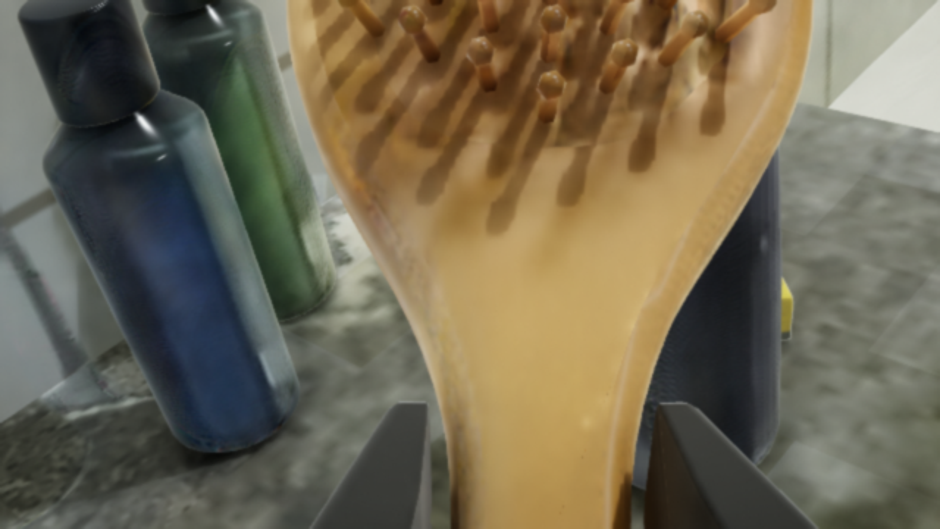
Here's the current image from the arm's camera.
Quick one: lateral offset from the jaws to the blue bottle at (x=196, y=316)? left 9.0 cm
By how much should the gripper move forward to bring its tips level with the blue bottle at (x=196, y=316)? 20.2 cm
